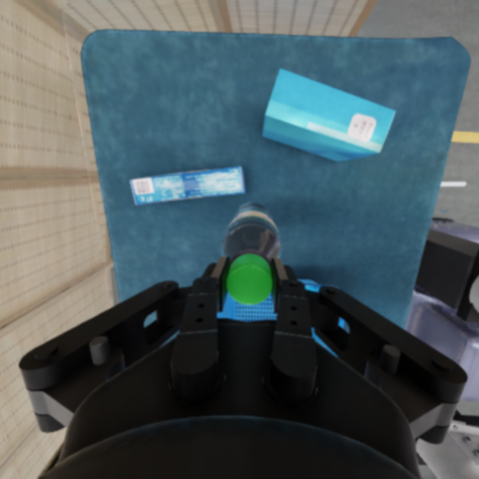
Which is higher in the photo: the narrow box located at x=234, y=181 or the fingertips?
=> In the photo, the narrow box located at x=234, y=181 appears higher than the fingertips.
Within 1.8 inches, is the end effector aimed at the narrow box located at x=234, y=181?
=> no
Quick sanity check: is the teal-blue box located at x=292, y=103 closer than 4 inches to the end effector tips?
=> no
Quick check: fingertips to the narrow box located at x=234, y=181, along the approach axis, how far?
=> Looks like 285 millimeters.
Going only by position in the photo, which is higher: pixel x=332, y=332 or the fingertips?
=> In the photo, the fingertips appear higher than pixel x=332, y=332.
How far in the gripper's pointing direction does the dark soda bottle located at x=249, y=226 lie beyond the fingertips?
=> 52 millimeters or so.
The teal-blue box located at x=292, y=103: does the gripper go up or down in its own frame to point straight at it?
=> Move the gripper up.
